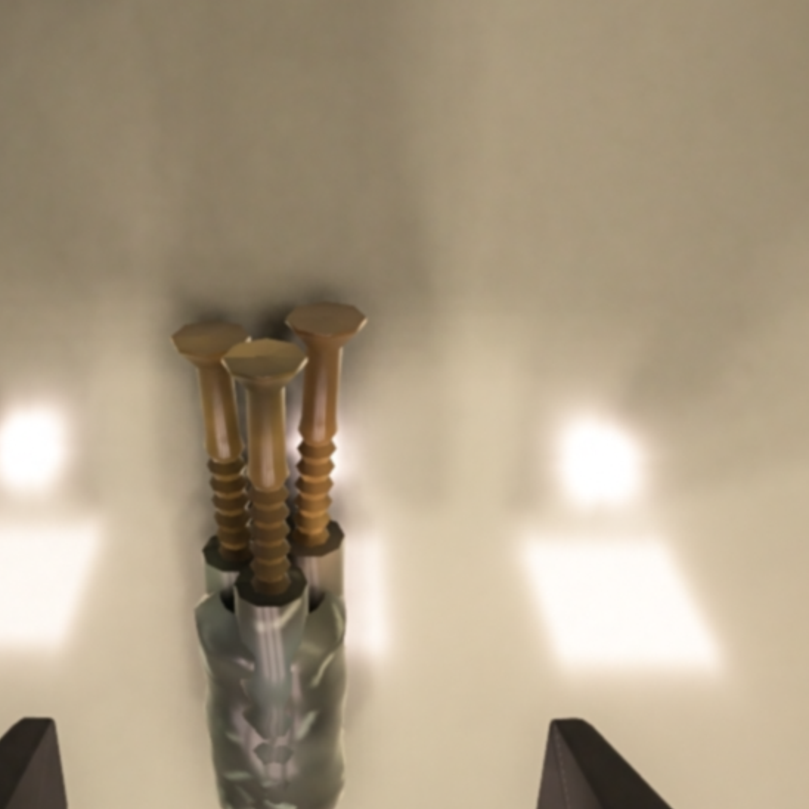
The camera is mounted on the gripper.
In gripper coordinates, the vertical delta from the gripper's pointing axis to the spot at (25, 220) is 4.4 centimetres up.
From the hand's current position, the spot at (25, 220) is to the left.
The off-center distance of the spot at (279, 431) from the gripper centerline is 0.2 centimetres to the left.
